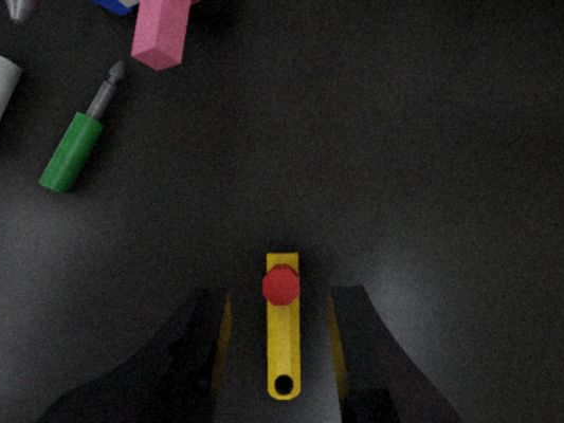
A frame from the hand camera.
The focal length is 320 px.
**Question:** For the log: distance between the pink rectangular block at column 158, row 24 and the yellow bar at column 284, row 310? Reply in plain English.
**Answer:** I get 137 millimetres.

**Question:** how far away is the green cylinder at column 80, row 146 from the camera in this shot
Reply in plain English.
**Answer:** Approximately 181 millimetres.

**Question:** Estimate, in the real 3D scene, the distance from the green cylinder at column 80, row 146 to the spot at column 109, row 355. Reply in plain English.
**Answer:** roughly 119 millimetres

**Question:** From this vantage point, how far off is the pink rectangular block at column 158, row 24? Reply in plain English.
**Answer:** 119 millimetres, roughly.

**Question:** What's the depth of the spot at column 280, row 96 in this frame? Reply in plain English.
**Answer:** 193 millimetres or so.

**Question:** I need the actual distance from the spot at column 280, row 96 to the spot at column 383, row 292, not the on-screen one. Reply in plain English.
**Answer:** 131 millimetres or so.

